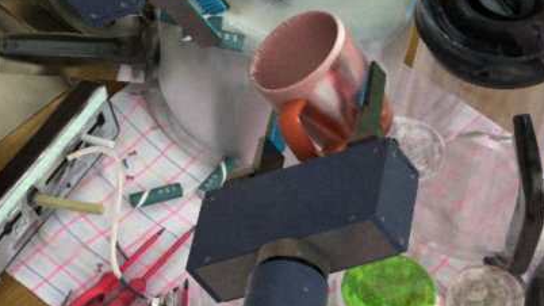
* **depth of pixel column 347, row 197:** 1.60 meters.
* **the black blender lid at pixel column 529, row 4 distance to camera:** 1.87 meters.
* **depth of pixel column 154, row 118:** 2.12 meters.
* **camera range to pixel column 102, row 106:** 2.06 meters.
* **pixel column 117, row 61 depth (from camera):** 2.09 meters.
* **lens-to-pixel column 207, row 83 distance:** 2.02 meters.
